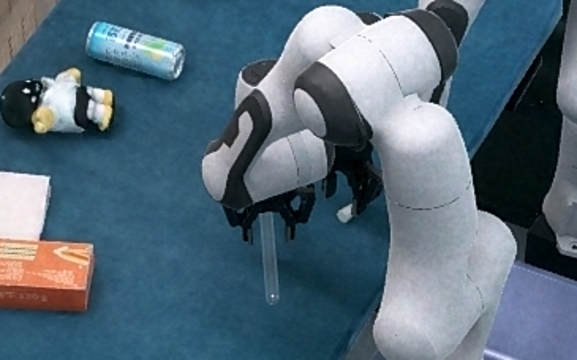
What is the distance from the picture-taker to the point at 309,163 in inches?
158.14

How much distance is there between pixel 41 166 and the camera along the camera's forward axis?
14.622 ft

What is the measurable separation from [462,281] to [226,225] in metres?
0.705

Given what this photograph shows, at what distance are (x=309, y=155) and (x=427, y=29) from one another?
1.330ft

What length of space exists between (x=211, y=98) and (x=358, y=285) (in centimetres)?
43.3

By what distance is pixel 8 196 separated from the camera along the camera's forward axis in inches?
172.74

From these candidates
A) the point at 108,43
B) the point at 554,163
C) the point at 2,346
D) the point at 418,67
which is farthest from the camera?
the point at 554,163

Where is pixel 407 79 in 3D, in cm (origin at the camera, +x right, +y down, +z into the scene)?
(14.5, -12.3, 364.7)

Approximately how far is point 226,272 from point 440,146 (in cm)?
76.3

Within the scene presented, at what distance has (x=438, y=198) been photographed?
3.664 meters

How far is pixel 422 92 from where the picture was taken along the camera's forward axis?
367.7cm

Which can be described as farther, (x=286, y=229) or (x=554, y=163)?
(x=554, y=163)

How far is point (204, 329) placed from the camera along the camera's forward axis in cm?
424.5

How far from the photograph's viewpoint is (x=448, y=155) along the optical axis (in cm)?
363.9

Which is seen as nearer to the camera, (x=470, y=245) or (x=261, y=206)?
(x=470, y=245)

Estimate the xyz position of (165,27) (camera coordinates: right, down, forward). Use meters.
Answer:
(-0.193, -0.239, 4.659)

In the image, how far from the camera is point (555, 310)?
4.234 m

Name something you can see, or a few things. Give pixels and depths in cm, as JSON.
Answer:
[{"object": "orange box", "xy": [41, 288], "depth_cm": 423.2}, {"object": "glass test tube", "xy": [272, 288], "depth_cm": 427.2}, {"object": "light blue drink can", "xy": [158, 60], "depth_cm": 454.4}]
